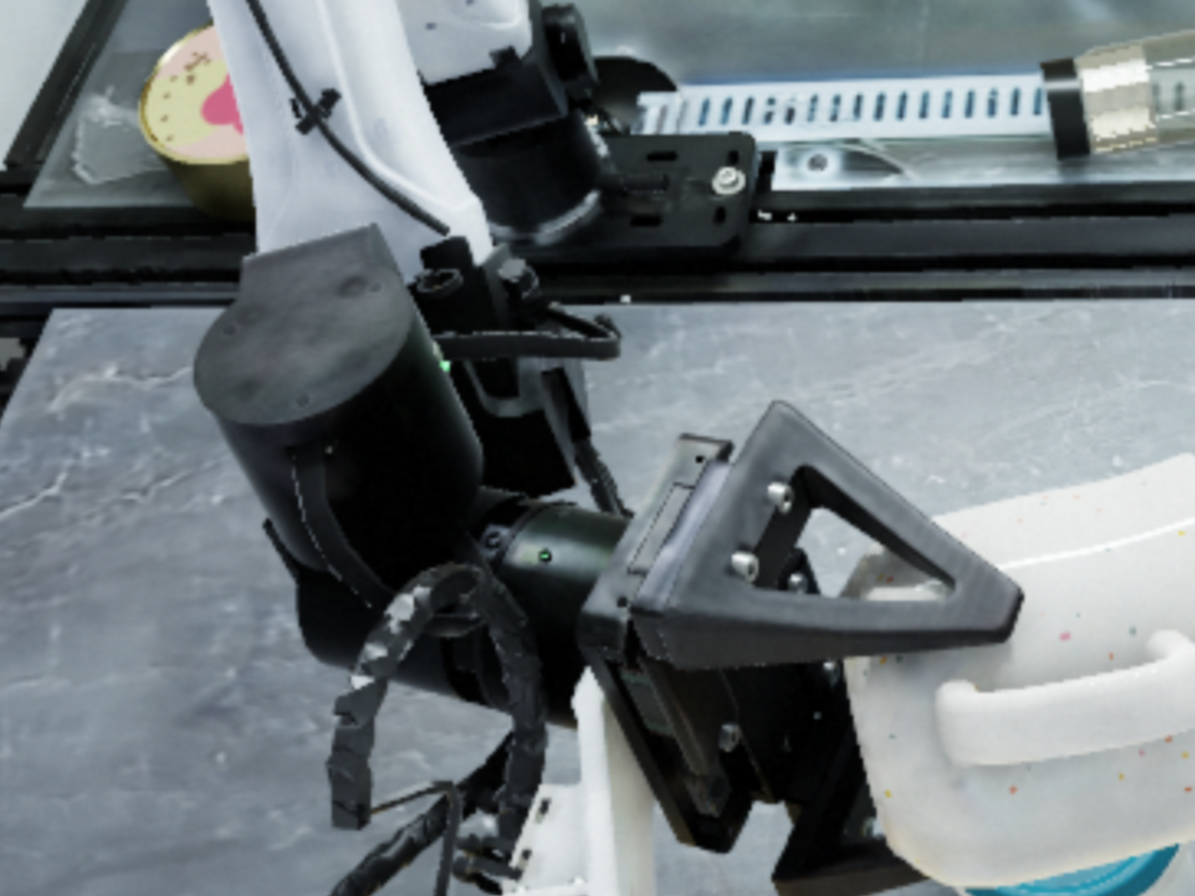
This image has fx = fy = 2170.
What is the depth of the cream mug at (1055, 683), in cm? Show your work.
True span: about 8.6 cm
Edges: (1010, 499), (1100, 862)
Span in pixels = sqrt((1100 - 1010)^2 + (862 - 499)^2) = 374 px
Depth = focal length * true span / span in pixels = 2170 * 8.6 / 374 = 49.9 cm
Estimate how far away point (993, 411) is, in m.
0.918
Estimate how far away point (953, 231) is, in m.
0.987
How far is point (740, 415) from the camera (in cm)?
94.0
